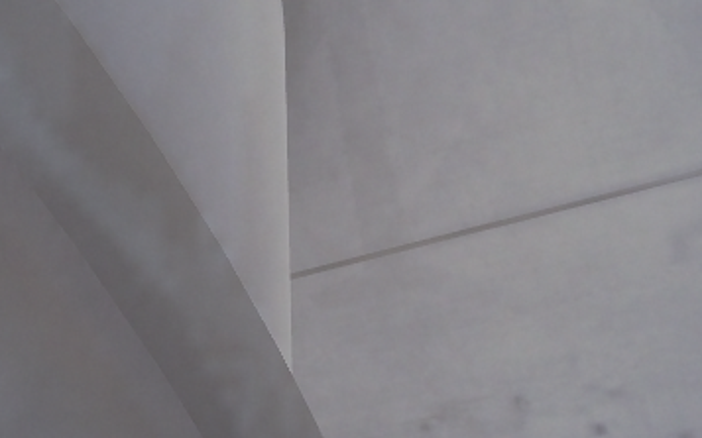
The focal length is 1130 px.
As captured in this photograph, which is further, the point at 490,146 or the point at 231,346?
the point at 490,146

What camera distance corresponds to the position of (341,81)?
0.283 metres

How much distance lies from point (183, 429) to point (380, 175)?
0.254 metres

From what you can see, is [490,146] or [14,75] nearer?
[14,75]

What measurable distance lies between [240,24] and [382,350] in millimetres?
176

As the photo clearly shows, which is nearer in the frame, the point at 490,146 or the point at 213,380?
the point at 213,380

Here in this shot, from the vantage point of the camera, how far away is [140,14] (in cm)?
9.5

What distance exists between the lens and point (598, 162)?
0.292 metres

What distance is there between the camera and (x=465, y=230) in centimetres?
29.9

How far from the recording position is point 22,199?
0.037m

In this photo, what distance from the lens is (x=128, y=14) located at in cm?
9.1

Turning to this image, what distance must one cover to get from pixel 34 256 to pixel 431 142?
25.5 cm

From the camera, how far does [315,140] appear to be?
28.9 cm

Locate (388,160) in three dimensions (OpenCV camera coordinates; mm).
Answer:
(10, -15, 291)

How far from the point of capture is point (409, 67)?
11.09 inches

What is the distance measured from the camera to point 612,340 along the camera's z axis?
1.027 ft

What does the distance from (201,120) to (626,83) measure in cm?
20.2

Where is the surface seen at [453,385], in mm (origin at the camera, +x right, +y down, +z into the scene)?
(29, 47, 319)

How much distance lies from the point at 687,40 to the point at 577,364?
0.094m

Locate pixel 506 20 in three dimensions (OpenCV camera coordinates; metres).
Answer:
(0.038, -0.048, 0.277)

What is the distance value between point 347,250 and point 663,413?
0.103 metres
